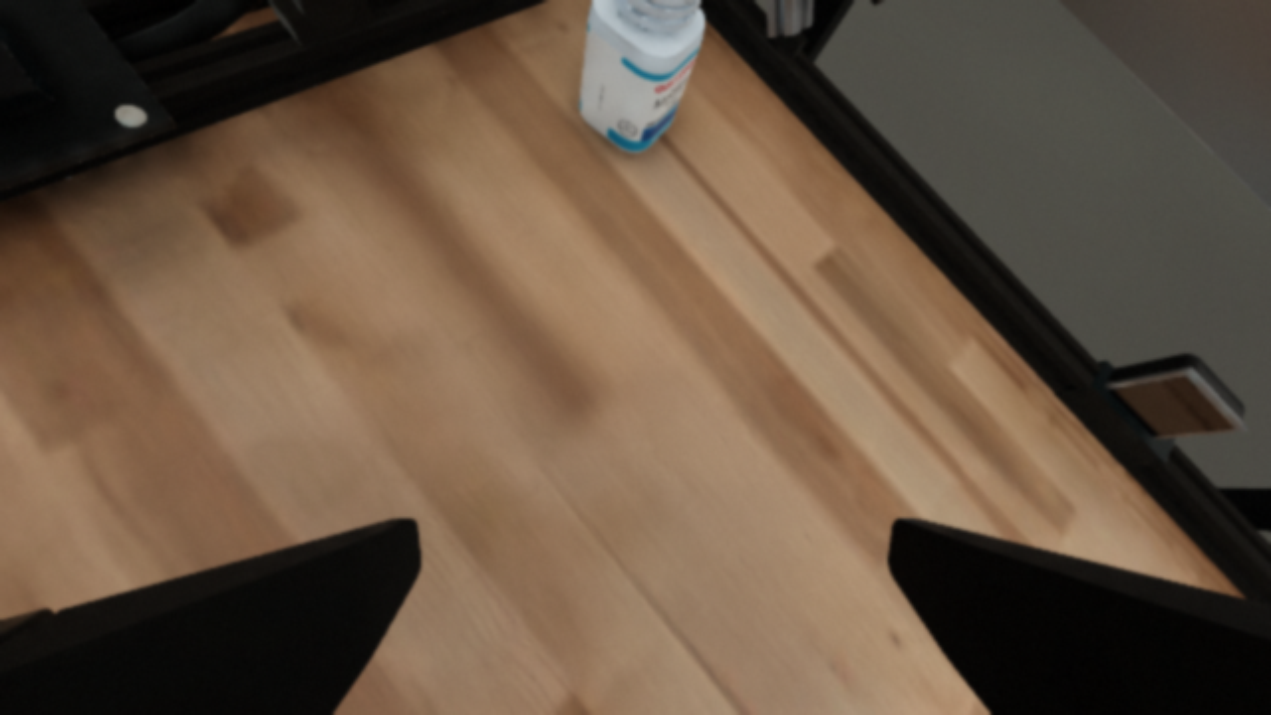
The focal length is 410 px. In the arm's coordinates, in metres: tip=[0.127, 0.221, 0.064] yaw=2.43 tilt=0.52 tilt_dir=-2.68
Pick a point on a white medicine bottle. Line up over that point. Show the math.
White medicine bottle: at (628, 66)
Spot straight below the gripper: (584, 496)
Gap right in the image ≈ 0.009 m
Gap up in the image ≈ 0.191 m
Image right, in the arm's axes = (cos(yaw), sin(yaw)) = (cos(2.43), sin(2.43)) = (-0.757, 0.653)
Image up, in the arm's axes = (-sin(yaw), cos(yaw)) = (-0.653, -0.757)
Move = gap right * image right + gap up * image up = 0.009 * (-0.757, 0.653) + 0.191 * (-0.653, -0.757) = (-0.132, -0.139) m
Target = tip + move = (0.127, 0.221) + (-0.132, -0.139) = (-0.005, 0.082) m
Length of the move = sqrt((-0.132)^2 + (-0.139)^2) = 0.192 m
Lined up before moving (within 0.02 m)? 0.192 >= 0.02, so no
